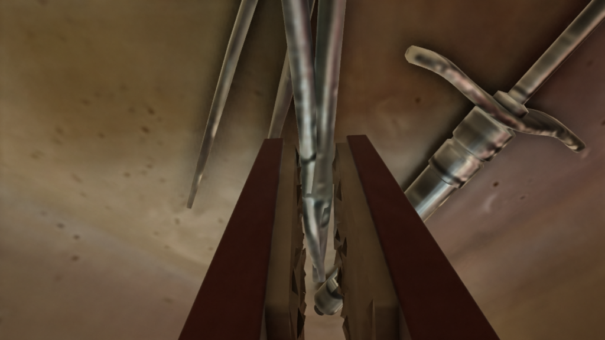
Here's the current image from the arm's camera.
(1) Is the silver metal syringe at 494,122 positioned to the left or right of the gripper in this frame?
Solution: Right for the silver metal syringe at 494,122.
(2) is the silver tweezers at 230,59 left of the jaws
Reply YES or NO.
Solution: YES.
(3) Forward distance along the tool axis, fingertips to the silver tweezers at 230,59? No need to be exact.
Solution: Approximately 2 cm.
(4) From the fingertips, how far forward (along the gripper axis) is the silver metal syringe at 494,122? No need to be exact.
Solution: Close to 3 cm.
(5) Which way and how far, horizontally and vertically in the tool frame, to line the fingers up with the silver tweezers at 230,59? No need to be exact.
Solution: It's 2 cm left and 2 cm up.
